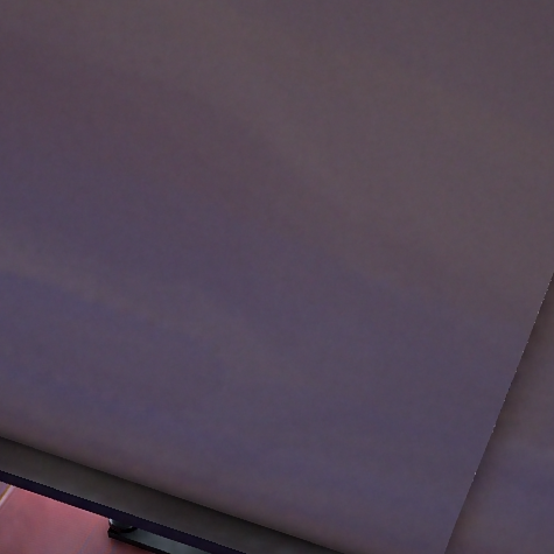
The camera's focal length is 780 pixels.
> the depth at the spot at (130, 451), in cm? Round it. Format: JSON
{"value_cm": 65}
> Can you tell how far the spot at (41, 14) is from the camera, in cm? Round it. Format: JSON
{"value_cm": 40}
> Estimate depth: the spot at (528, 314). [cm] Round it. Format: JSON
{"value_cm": 42}
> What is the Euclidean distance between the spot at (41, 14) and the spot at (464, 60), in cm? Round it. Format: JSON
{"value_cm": 22}
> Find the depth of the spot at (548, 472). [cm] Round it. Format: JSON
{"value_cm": 52}
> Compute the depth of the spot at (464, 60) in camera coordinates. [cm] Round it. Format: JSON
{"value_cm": 34}
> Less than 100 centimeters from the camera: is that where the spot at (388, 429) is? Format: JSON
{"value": true}
